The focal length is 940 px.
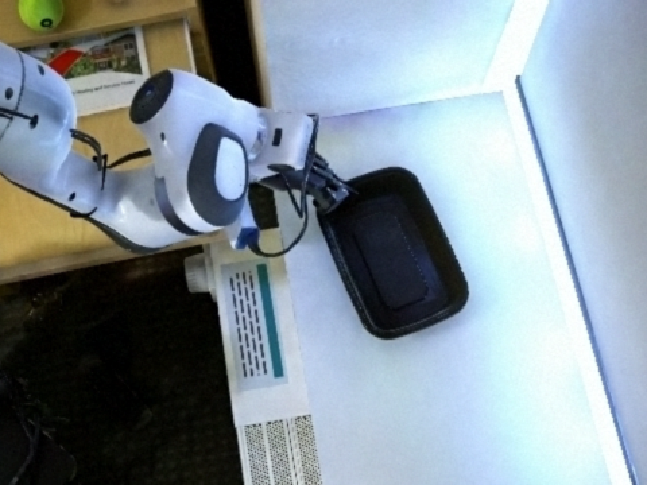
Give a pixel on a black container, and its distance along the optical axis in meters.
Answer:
(414, 251), 1.274 meters

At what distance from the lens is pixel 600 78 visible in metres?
1.030

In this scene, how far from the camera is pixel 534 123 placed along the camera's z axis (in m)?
1.286

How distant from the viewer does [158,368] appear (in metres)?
2.029

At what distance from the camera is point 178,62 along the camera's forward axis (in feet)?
4.886

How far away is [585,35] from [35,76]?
59.5 cm

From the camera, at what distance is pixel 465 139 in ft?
4.424

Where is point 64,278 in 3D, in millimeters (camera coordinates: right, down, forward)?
(-578, 80, 2090)

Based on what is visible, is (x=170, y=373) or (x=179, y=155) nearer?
(x=179, y=155)

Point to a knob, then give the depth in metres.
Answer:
(197, 272), 1.469 metres

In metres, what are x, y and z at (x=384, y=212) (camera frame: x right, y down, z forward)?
(0.084, -0.042, 1.290)

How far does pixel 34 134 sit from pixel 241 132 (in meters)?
0.285

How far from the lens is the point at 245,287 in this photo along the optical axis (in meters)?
1.446

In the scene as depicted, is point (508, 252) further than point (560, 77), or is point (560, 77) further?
point (508, 252)

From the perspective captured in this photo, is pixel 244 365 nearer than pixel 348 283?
No

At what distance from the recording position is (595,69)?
1040 mm

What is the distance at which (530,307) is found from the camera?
49.52 inches

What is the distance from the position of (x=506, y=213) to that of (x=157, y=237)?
0.509 metres

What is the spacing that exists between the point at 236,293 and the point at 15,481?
425mm
